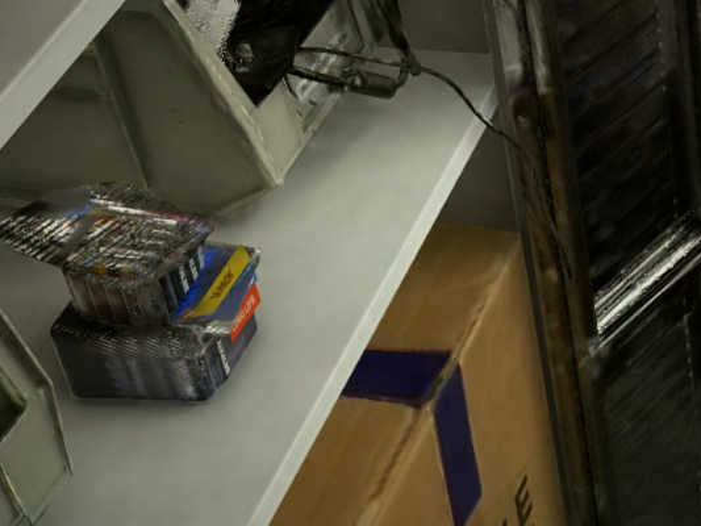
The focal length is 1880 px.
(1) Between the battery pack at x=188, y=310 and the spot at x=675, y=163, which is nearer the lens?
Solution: the battery pack at x=188, y=310
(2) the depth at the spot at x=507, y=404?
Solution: 1.32 m
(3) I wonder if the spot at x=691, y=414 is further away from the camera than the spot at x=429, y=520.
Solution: yes
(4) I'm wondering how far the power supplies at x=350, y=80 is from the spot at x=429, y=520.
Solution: 0.29 m
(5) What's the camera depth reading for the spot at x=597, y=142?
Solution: 1.31 m
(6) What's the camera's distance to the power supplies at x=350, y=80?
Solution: 1.14 m
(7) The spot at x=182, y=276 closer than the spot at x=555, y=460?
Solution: yes
